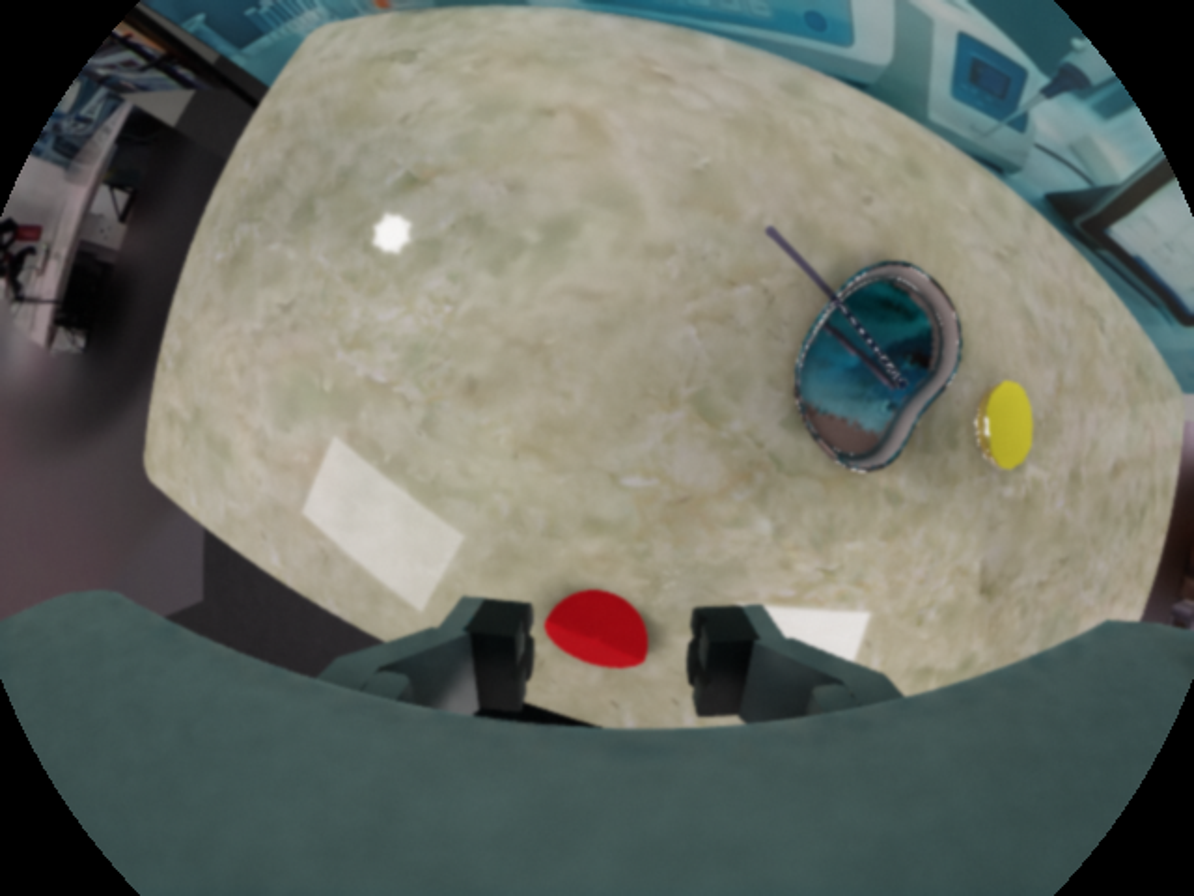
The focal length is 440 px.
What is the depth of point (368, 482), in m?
0.35
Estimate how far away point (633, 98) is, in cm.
31.4
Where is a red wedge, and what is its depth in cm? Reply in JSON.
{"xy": [599, 615], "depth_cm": 32.7}
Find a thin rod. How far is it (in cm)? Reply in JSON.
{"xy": [872, 346], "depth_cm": 29.4}
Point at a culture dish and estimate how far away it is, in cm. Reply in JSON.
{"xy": [1004, 400], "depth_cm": 28.7}
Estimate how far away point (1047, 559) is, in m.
0.30
